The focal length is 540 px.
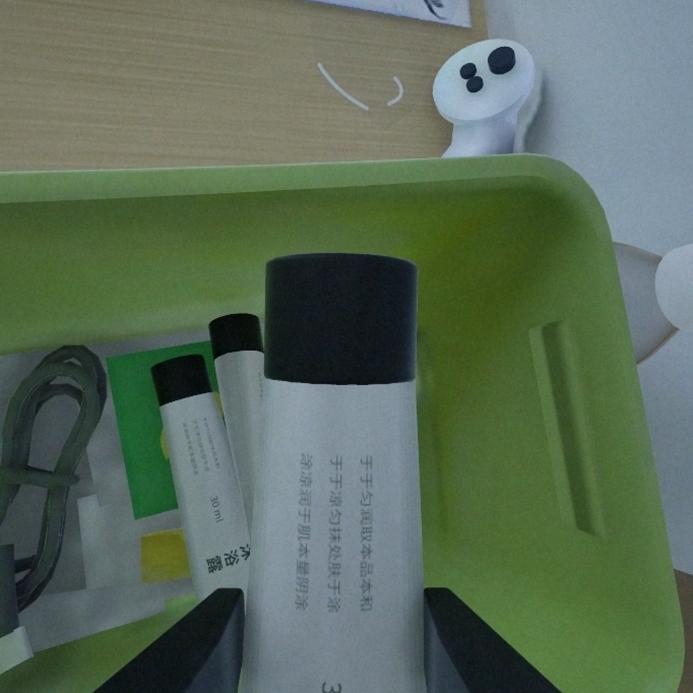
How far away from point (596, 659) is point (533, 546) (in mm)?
43

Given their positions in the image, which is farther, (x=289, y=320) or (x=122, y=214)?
(x=122, y=214)

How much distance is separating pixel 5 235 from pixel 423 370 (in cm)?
18.5

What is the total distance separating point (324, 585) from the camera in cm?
7.7

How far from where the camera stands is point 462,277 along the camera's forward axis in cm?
22.6

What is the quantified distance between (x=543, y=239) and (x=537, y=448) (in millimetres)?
78

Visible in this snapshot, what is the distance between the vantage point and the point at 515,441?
21.5cm

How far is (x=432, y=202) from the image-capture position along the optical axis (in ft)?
0.541

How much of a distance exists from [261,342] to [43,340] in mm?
98

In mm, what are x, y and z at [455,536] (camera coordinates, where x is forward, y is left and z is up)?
(257, -52, -90)

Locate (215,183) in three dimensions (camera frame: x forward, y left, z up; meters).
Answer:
(0.130, 0.032, 0.039)

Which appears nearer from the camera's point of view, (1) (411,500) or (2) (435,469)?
(1) (411,500)

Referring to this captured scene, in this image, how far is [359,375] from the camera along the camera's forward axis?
0.246 ft

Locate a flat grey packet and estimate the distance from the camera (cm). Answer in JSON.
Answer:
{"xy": [42, 627], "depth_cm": 23.7}

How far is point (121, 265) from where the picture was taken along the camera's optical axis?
0.164m

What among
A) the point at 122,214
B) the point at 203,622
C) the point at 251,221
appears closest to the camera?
the point at 203,622

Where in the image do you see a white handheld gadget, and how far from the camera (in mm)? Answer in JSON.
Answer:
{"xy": [498, 71], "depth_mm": 313}

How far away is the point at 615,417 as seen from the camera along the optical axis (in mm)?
174

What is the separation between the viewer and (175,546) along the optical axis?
245mm
